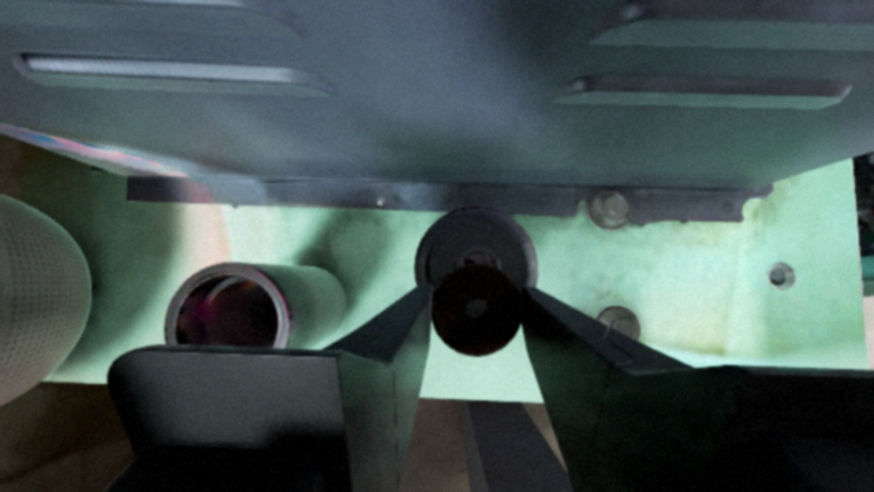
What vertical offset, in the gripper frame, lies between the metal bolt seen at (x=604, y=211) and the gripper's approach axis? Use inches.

That's 0.1in up, gripper frame.

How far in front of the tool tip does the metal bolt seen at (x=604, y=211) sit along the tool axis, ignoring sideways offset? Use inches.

About 4.8in along the axis.

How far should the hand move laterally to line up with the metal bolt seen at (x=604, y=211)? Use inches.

3.9in to the right or so.

